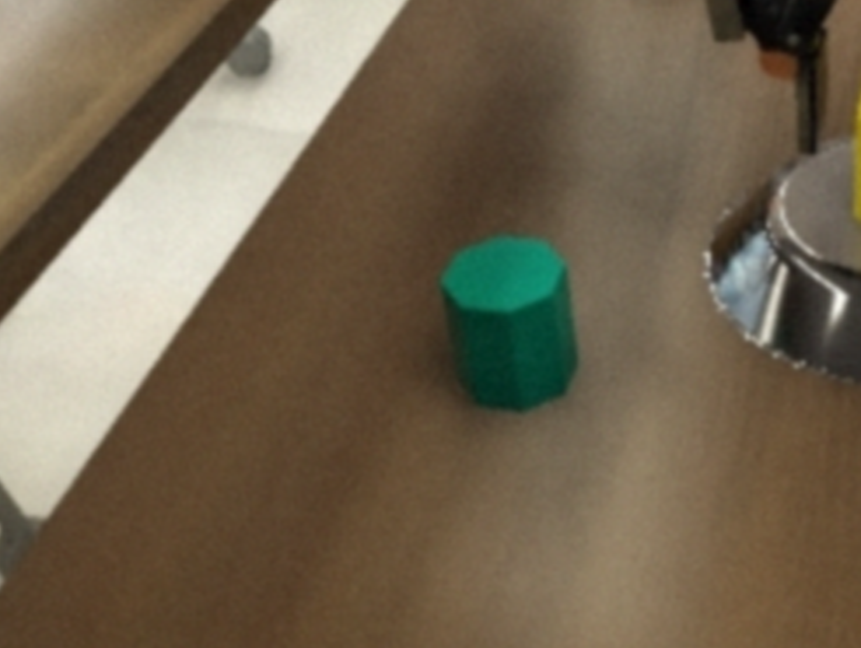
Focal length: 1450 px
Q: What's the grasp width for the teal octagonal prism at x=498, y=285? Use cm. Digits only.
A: 3.9
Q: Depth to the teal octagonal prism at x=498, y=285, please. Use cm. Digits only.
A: 44.0
